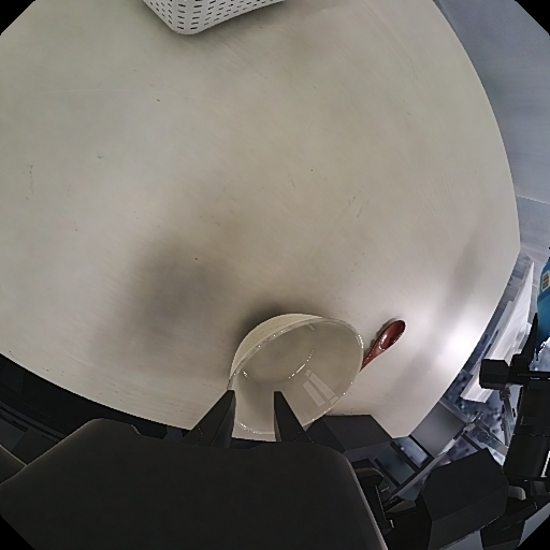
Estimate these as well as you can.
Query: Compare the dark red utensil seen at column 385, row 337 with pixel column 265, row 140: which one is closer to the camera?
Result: The nearer one is pixel column 265, row 140.
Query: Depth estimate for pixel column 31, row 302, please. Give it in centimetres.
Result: It's 13.5 cm away.
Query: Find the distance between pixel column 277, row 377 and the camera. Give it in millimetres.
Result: 243 mm or so.
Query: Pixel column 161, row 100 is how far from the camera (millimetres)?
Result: Estimated at 133 mm.
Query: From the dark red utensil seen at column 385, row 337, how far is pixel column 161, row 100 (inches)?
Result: Straight line: 13.7 in.
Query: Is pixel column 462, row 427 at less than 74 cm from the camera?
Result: No.
